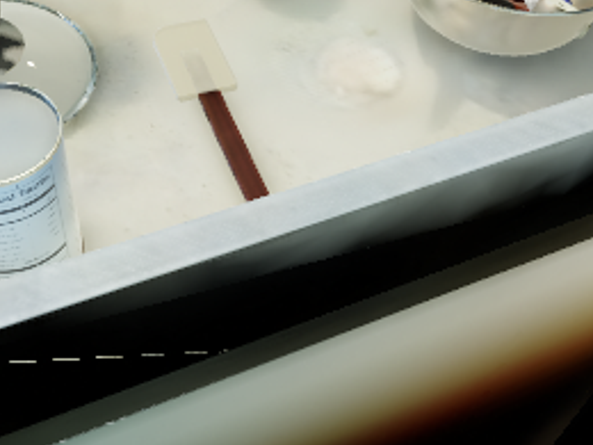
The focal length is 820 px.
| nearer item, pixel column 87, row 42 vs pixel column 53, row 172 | Pixel column 53, row 172. |
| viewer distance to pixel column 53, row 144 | 425 mm. |
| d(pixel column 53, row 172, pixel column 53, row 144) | 14 mm. |
